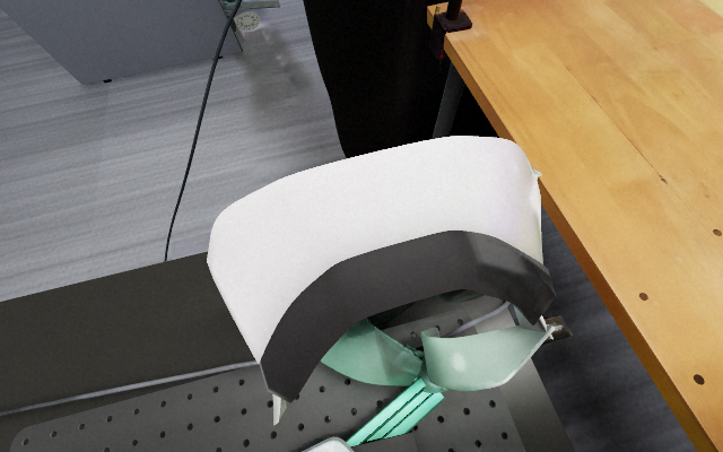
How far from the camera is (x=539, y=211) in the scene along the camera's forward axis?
0.513 ft

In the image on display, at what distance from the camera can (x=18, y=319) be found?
34.6 cm

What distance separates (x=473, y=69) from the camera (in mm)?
475

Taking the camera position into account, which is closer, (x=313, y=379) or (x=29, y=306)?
(x=313, y=379)

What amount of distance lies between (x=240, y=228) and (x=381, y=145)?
0.999m

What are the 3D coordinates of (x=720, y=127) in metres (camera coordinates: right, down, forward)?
(0.485, -0.134, 0.409)

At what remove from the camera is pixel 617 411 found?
99.5 cm

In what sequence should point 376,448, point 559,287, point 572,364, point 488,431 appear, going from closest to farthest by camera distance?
point 376,448
point 488,431
point 572,364
point 559,287

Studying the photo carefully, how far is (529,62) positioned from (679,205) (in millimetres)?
284

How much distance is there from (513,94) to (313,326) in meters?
0.464

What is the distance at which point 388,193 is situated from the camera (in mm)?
131

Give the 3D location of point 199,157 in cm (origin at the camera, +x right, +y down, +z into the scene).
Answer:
(-81.1, -34.2, 151.4)

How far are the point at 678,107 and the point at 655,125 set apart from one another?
0.054m

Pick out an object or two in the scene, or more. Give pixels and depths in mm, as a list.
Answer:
- white vr headset [305, 249]: 134 mm

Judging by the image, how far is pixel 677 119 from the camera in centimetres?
41.8

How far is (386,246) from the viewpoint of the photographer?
0.136m

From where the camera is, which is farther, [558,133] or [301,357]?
[558,133]

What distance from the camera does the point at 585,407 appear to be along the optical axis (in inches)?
39.49
